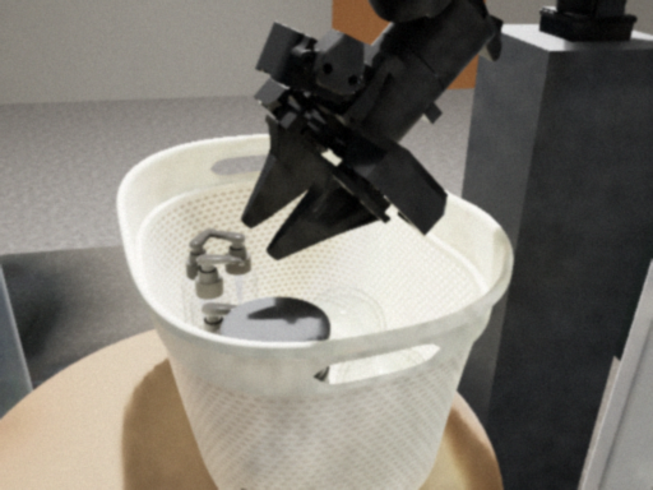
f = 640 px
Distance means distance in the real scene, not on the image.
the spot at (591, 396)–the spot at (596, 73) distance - 0.372 meters
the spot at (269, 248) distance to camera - 0.413 meters
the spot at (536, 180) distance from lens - 0.587 meters
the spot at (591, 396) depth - 0.730 meters
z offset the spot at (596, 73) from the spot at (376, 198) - 0.156 meters
